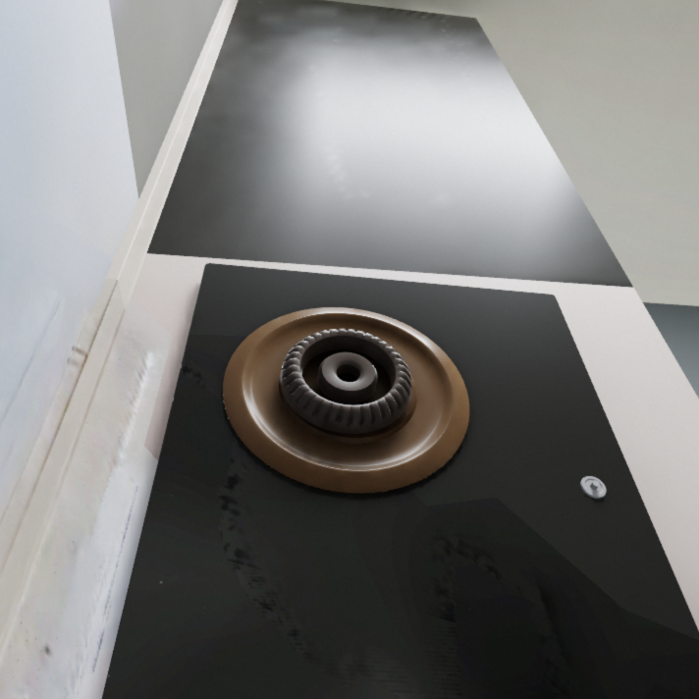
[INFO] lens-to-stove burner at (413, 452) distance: 52 cm
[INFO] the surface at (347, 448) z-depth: 51 cm
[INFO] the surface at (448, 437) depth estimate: 53 cm
